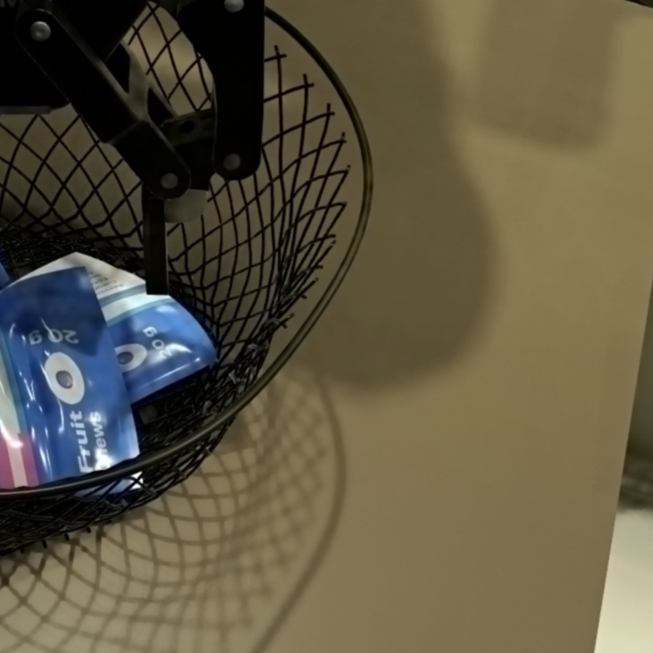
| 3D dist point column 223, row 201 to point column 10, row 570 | 165 millimeters. |
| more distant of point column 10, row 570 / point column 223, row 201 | Point column 223, row 201. |
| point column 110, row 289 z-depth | 427 millimeters. |
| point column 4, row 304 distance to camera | 403 millimeters. |
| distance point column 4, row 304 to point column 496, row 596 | 181 millimeters. |
